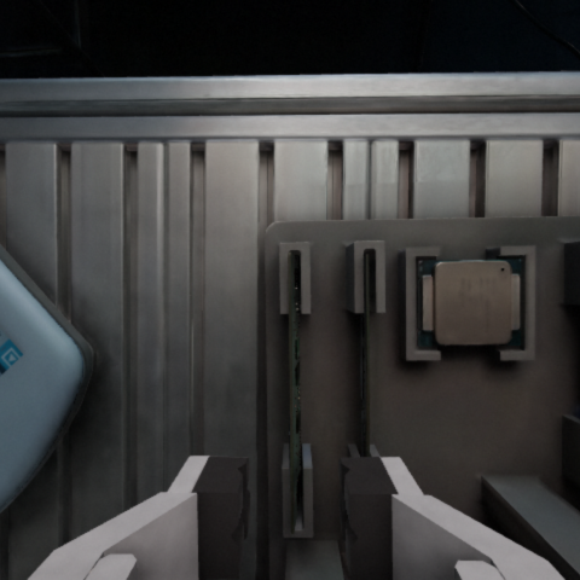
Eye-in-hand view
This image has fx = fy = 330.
### How far to the left or right of where the gripper is pointing is the silver cpu at (464, 296) in centimeters?
From here, 8.6cm right.

### What is the depth gap between the gripper fingertips and the silver cpu at (464, 296), along the approach direction only in centimeters?
About 8.7cm.

### Looking at the gripper, is the point at (372, 232) off to its left or its right?
Right, that's it.

### How far does the camera sit from the green ram at (291, 266) in centimeters?
15.9cm.

### i need the depth for the point at (372, 232)
I need it in centimeters.
18.3cm.

### What is the remaining forward travel for the fingers to reach the point at (285, 296) in centimeters?
Estimated 7.7cm.

